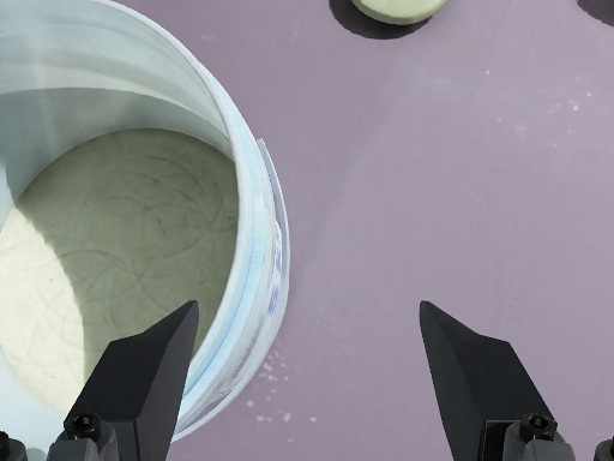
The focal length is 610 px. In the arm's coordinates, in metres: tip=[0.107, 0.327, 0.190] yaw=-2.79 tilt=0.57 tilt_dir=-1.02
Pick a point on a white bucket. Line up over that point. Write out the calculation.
White bucket: pixel (58, 100)
Where the gripper would land: (353, 337)
Gap right in the image ≈ -0.152 m
Gap up in the image ≈ 0.125 m
Image right, in the arm's axes = (cos(yaw), sin(yaw)) = (cos(-2.79), sin(-2.79)) = (-0.939, -0.344)
Image up, in the arm's axes = (-sin(yaw), cos(yaw)) = (0.344, -0.939)
Move = gap right · image right + gap up · image up = -0.152 · (-0.939, -0.344) + 0.125 · (0.344, -0.939) = (0.186, -0.065) m
Target = tip + move = (0.107, 0.327) + (0.186, -0.065) = (0.293, 0.262) m
Distance to move = √(0.186² + (-0.065)²) = 0.197 m
Lined up before moving (within 0.02 m)? 0.197 ≥ 0.02, so no
